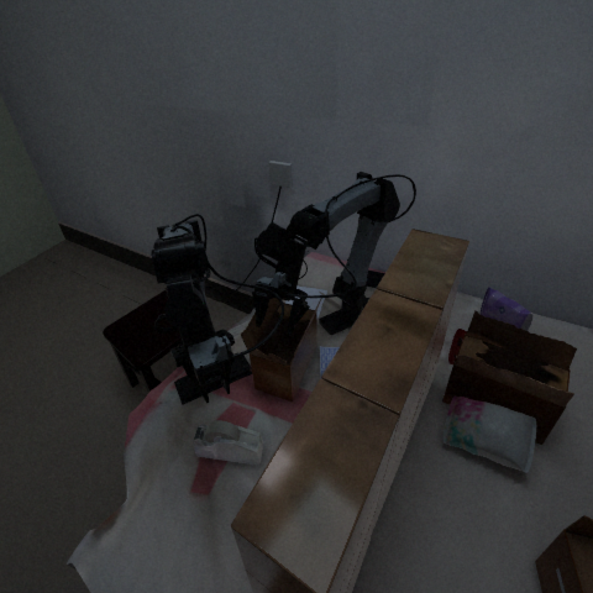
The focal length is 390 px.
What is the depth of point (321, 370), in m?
1.050
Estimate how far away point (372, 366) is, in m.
0.540
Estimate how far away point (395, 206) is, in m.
0.999
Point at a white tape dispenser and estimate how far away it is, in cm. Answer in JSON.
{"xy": [251, 444], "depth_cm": 89.7}
